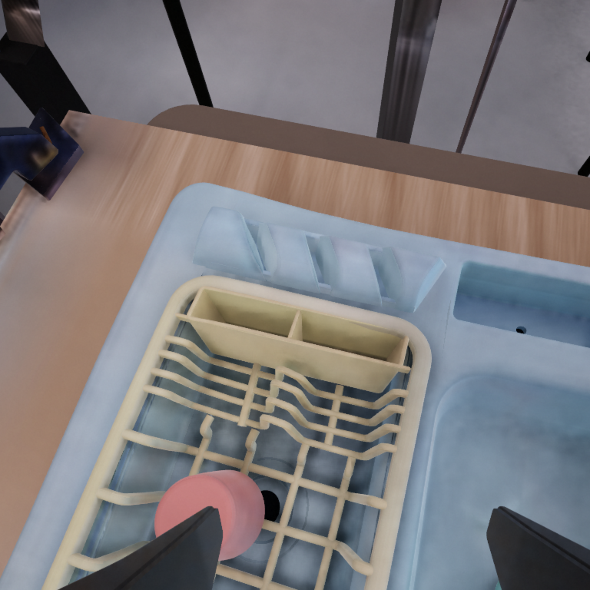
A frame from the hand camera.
Operator: What's the distance between the gripper's fingertips and the yellow dish rack at (256, 323)?
Robot: 16.0 cm
Operator: Determine how far the end effector tips are from pixel (171, 508).
Robot: 11.2 cm
Operator: What's the forward offset of pixel (386, 238) from the fingertips along the tool axis?
Robot: 16.3 cm
Operator: does pixel (263, 535) fall within 7 cm of gripper tips
Return a boolean.
Robot: false
Operator: How far should the hand move laterally to line up with pixel (386, 238)?
Robot: right by 2.3 cm
